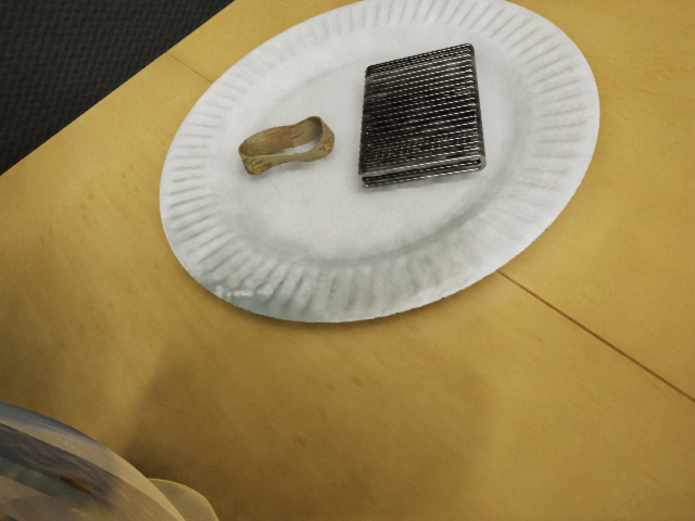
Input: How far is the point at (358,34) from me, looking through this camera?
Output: 31 centimetres.
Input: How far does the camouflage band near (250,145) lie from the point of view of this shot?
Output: 27 centimetres.
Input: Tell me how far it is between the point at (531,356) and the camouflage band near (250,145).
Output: 18 centimetres.
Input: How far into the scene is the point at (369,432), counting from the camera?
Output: 18 centimetres.
